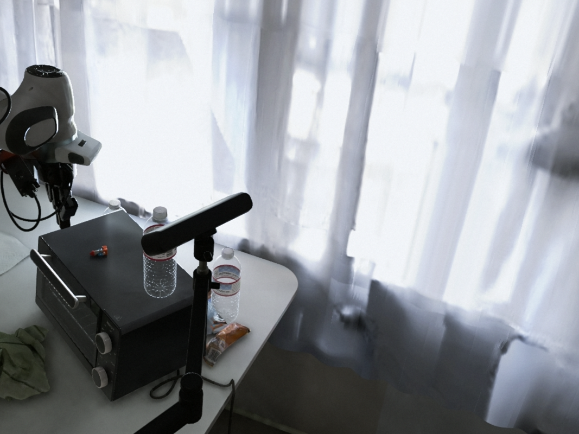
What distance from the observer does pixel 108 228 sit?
66.75 inches

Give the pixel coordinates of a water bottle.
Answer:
[228, 298]

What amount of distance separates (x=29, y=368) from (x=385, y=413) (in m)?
1.118

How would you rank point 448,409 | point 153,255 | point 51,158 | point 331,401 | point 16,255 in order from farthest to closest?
point 331,401, point 448,409, point 16,255, point 51,158, point 153,255

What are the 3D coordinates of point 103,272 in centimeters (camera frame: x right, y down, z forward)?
(-38.2, 11.3, 157.3)

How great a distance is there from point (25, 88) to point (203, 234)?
0.565m

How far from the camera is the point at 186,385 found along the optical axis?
85.3cm

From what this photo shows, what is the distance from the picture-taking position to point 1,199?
6.840 feet

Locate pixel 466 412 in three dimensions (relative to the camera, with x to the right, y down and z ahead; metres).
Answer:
(0.498, 0.550, 2.143)

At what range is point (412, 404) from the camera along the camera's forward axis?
7.230 feet

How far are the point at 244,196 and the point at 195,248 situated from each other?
9.9 centimetres

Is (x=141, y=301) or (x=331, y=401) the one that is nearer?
(x=141, y=301)

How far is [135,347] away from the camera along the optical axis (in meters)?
1.491

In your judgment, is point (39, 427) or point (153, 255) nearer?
point (153, 255)

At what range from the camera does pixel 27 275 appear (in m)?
1.843

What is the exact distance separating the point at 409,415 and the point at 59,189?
1256 mm

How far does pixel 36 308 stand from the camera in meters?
1.753

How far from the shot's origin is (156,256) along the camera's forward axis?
145.9cm

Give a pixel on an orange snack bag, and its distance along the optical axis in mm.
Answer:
[231, 329], 1716 mm
